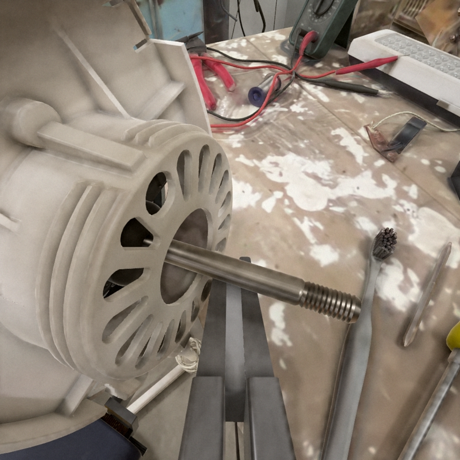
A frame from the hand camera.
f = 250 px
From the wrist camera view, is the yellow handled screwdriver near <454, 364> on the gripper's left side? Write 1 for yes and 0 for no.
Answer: 0
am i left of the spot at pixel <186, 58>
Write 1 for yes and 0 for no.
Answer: 0
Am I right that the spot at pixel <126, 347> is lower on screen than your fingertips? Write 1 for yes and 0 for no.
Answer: 1
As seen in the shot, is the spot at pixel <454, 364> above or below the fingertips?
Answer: below
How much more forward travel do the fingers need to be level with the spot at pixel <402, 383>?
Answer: 0.6 in
